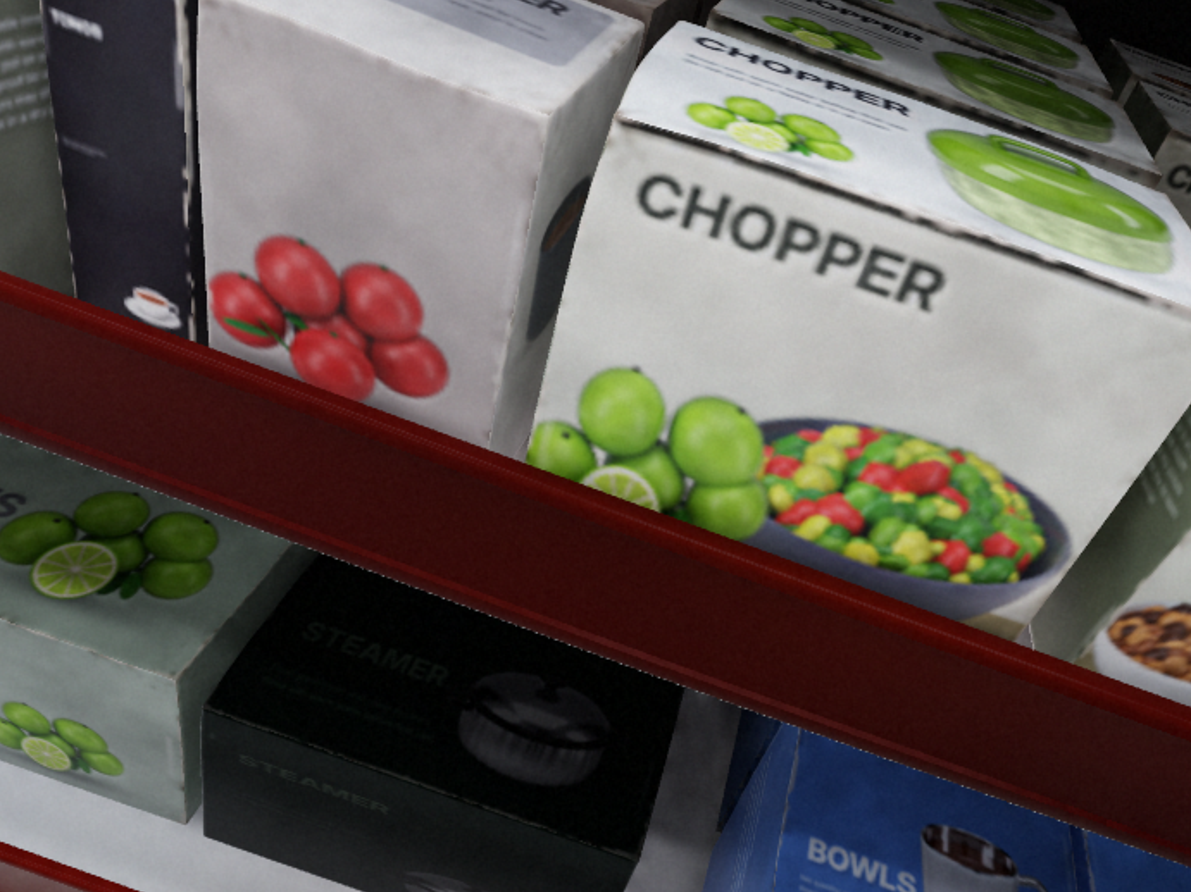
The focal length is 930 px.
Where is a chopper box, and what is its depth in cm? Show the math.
Pixel: (785, 350)
Edges: (579, 229), (1161, 443)
Span in the image = √((1161 − 579)² + (443 − 229)²) = 620 px
True span ≈ 12.4 cm
Distance = focal length × true span / span in the image = 930 × 12.4 / 620 = 18.6 cm
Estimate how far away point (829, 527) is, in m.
0.212
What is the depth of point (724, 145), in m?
0.169
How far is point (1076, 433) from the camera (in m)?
0.189
